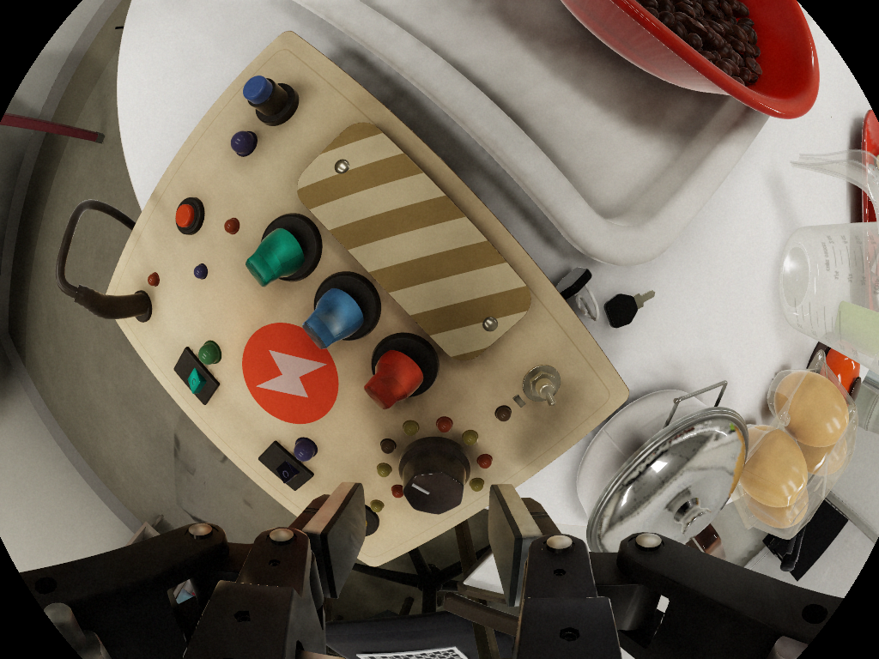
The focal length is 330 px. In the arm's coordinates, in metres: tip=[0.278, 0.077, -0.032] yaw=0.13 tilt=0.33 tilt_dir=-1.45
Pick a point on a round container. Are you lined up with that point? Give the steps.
Round container: pixel (607, 468)
Going straight down, the gripper lands at: (427, 499)
Offset right in the picture ≈ 0.078 m
Offset up in the picture ≈ -0.009 m (measured in the arm's xy plane; from this camera angle, the point appears above the landing spot)
Picture right, in the arm's axes = (cos(yaw), sin(yaw)) = (cos(0.13), sin(0.13)) = (0.992, 0.130)
Picture up, in the arm's axes = (-sin(yaw), cos(yaw)) = (-0.130, 0.992)
Move = offset right × picture right + offset up × picture up = 0.078 × (0.992, 0.130) + (-0.009) × (-0.130, 0.992) = (0.079, 0.001) m
Target = tip + move = (0.278, 0.077) + (0.079, 0.001) = (0.357, 0.078) m
Length of the move = √(0.079² + 0.001²) = 0.079 m
Lined up (within 0.02 m)? 0.079 ≥ 0.02, so no
